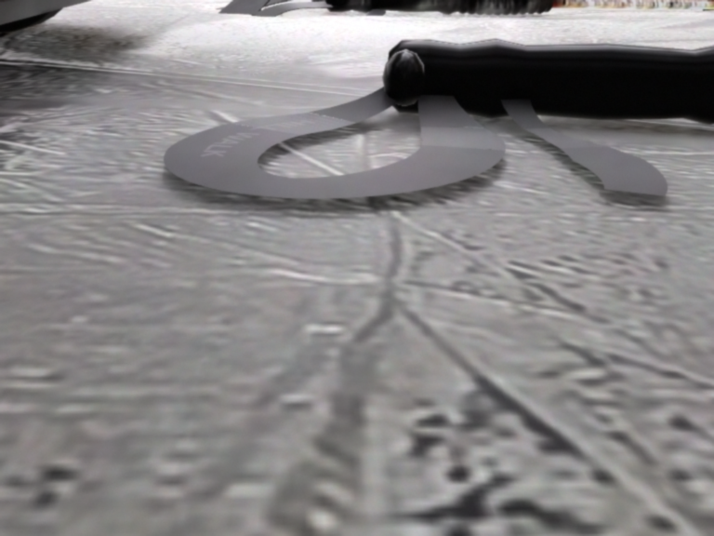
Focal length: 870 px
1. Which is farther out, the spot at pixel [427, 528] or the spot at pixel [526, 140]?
The spot at pixel [526, 140]
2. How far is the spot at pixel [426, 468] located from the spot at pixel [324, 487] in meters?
0.014 m
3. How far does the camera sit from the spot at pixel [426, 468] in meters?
0.118 m
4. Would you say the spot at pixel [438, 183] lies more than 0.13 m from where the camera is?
Yes
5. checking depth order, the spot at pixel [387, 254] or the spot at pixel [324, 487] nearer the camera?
The spot at pixel [324, 487]
